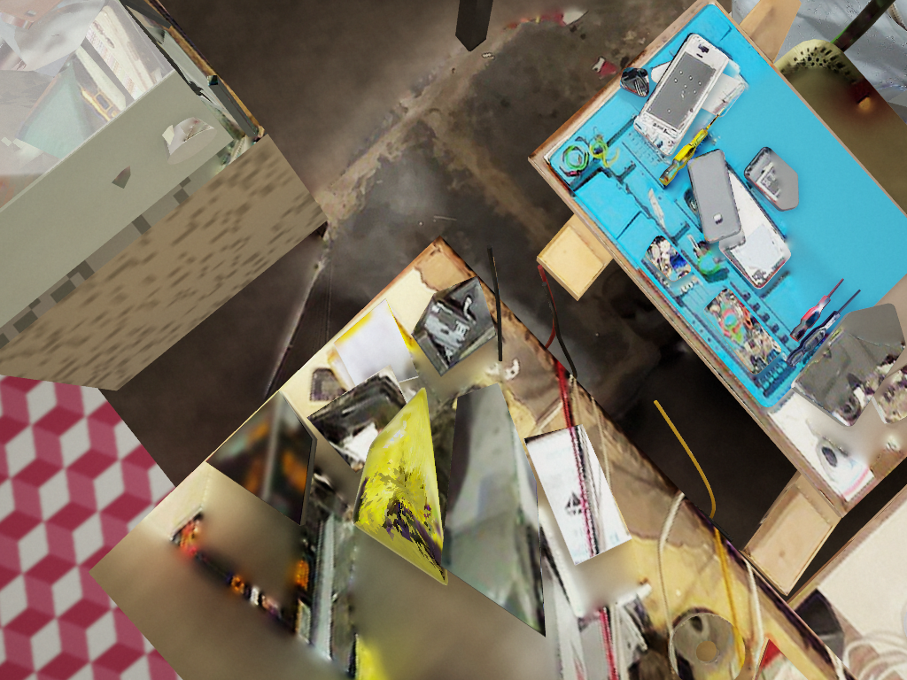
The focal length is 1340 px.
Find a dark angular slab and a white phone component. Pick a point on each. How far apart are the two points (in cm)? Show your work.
Dark angular slab: pixel (270, 445), depth ≈ 165.8 cm
White phone component: pixel (755, 256), depth ≈ 174.7 cm
Gap in the image plane ≈ 66.3 cm
Depth gap = 174.7 − 165.8 = 8.9 cm
Distance = √(gap in the image plane² + depth gap²) = √(66.3² + 8.9²) = 66.9 cm
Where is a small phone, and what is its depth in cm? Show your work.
Location: (763, 178)
Edge pixels: (753, 158), (798, 203)
Apparent size = √((798 − 753)² + (203 − 158)²) = 64 px
Real size ≈ 8.2 cm
Depth = focal length × real size / apparent size = 1340 × 8.2 / 64 = 171.7 cm
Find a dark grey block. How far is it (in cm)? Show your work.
Location: (447, 328)
Edge pixels: (419, 347), (486, 300)
Apparent size = √((486 − 419)² + (347 − 300)²) = 82 px
Real size ≈ 10.3 cm
Depth = focal length × real size / apparent size = 1340 × 10.3 / 82 = 168.3 cm
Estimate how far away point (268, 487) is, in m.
1.654
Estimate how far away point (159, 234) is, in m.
1.834
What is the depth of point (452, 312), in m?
1.695
